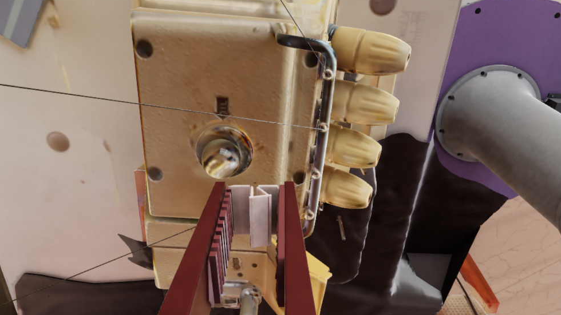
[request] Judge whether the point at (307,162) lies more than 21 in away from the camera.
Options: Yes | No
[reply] No
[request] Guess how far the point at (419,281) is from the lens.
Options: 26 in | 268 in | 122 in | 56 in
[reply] 26 in
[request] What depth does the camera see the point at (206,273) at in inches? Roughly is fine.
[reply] 5 in
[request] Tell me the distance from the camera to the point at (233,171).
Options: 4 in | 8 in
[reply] 8 in
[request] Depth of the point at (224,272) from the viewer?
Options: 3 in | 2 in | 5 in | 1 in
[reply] 5 in
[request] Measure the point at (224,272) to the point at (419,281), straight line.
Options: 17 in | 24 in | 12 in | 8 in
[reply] 24 in
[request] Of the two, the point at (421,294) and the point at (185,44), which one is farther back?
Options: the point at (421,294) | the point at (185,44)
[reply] the point at (421,294)
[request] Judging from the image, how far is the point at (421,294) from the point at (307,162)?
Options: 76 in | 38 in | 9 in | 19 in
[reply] 19 in
